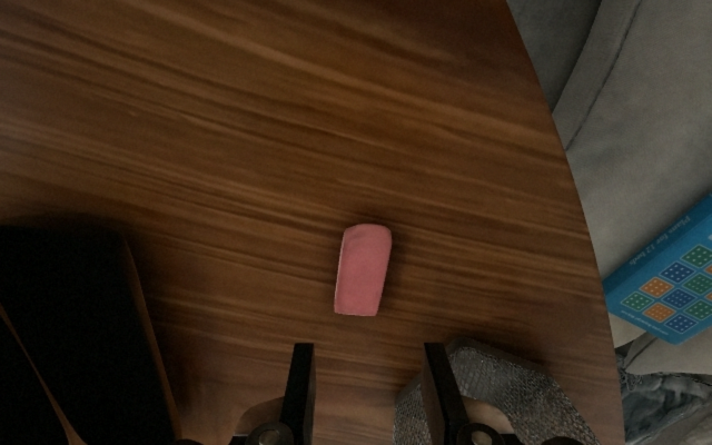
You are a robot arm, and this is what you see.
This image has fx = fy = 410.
Find the offset of the pink eraser at <361, 298> from the fingertip point, expressed in the gripper frame. [metres] Roughly is fine.

left by 0.00; up by 0.00; forward by 0.04

distance from fingertips to point <189, 407> (metres)? Roughly is fine. Just the number.

0.16

For alignment with point <32, 13>, would you move the gripper left or right?

left

